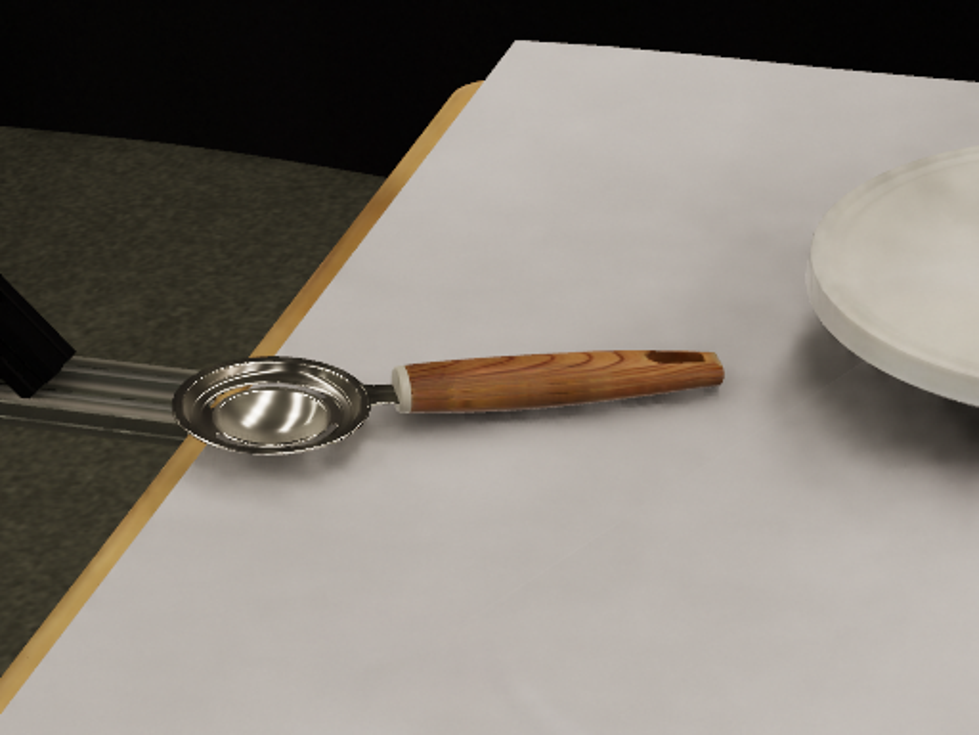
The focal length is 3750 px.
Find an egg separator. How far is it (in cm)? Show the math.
Pixel: (251, 420)
Opposite edges: (172, 407), (621, 399)
Size in pixels = √((621 - 172)² + (407 - 399)²) = 449 px
True size ≈ 16.5 cm
Depth = focal length × true size / size in pixels = 3750 × 16.5 / 449 = 137.8 cm
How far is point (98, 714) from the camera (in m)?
1.207
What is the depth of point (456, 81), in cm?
294.1
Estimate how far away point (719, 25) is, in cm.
282.7
